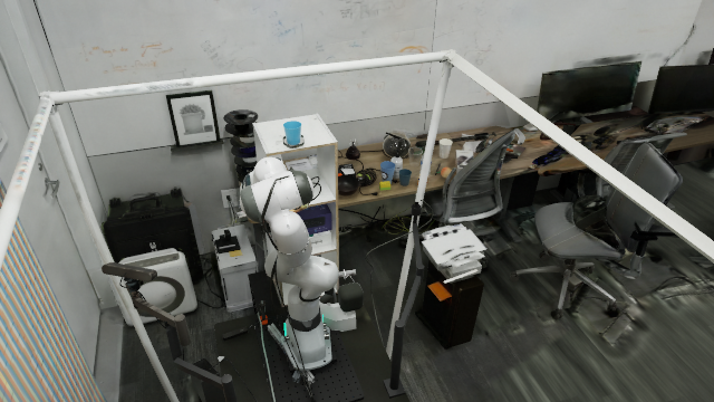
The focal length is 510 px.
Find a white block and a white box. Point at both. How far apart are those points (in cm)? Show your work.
White block: at (461, 258), depth ≈ 273.2 cm
White box: at (233, 283), depth ≈ 314.0 cm
Gap in the image plane ≈ 132.8 cm
Depth gap = 314.0 − 273.2 = 40.8 cm
Distance = √(gap in the image plane² + depth gap²) = √(132.8² + 40.8²) = 138.9 cm
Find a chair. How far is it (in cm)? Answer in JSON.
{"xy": [567, 222], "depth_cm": 325.2}
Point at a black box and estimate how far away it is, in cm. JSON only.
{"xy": [446, 318], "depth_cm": 297.8}
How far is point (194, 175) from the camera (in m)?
3.306
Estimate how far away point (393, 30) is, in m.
3.169
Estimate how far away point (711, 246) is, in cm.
98.1
